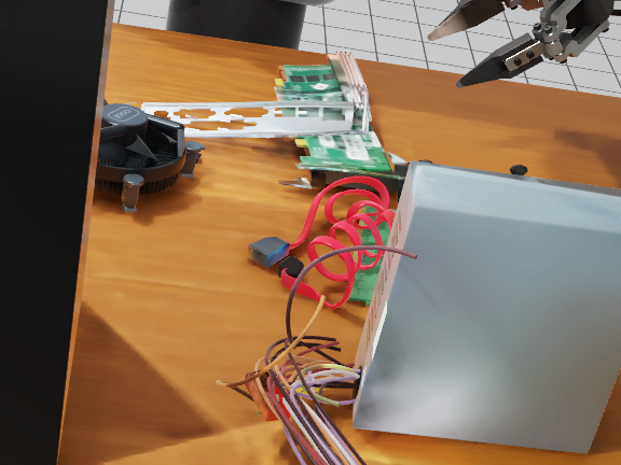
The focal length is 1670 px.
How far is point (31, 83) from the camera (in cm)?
77.7
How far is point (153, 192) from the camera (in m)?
1.175
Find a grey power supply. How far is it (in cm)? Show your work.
Position in the image: (471, 353)
Endpoints: (442, 164), (442, 438)
Apparent size = 438 − 164 = 274 px
Physical size ≈ 16.2 cm
Distance from the camera = focal length × physical size / apparent size = 1670 × 16.2 / 274 = 98.7 cm
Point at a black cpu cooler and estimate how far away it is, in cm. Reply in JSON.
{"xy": [124, 143], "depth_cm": 117.7}
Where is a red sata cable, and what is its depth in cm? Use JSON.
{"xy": [329, 239], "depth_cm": 108.7}
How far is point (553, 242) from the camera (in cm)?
91.5
